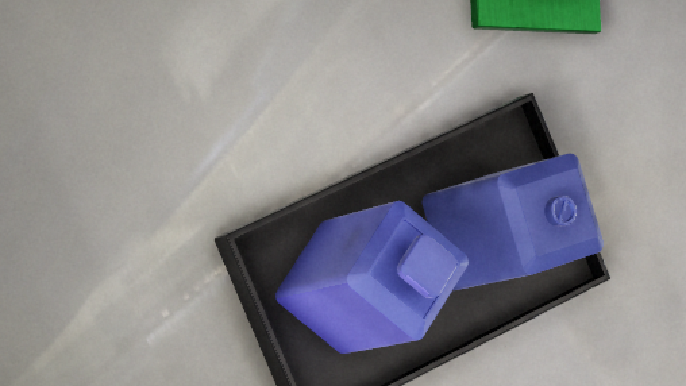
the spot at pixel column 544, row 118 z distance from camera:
4.5ft.
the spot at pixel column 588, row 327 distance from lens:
4.5ft.
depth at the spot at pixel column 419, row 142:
4.4ft.
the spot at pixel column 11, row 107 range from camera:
4.1ft.
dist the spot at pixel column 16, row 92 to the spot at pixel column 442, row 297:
0.6ft.
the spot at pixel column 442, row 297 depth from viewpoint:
4.1ft.
